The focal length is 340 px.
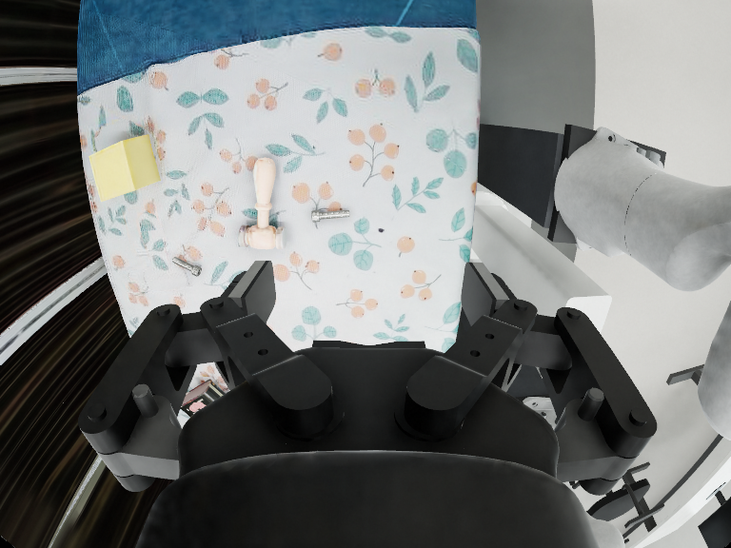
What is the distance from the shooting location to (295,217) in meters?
0.45

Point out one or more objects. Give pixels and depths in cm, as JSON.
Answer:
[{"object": "wooden toy hammer", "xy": [270, 239], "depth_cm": 43.3}, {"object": "yellow cube", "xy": [109, 165], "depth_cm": 34.7}]

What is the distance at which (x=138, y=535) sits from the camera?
2.050 feet

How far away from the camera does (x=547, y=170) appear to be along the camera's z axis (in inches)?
17.09

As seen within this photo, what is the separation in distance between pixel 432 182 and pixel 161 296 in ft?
1.52

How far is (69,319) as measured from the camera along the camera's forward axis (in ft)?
1.89

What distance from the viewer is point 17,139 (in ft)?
1.28

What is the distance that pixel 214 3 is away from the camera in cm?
32.1

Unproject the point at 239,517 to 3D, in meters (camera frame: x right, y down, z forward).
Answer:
(-0.012, 0.022, 0.024)

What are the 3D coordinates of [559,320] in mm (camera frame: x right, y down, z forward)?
(63, 15, 99)

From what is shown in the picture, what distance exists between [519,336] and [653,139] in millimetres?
1521

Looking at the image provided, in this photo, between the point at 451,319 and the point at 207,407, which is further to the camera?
the point at 451,319

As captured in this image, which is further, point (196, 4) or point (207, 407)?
point (196, 4)

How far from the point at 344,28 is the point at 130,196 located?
1.281 ft

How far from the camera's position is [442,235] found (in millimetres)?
458

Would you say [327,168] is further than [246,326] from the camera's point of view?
Yes

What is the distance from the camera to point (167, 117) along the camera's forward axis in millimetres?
384

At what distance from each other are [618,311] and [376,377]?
5.623 ft
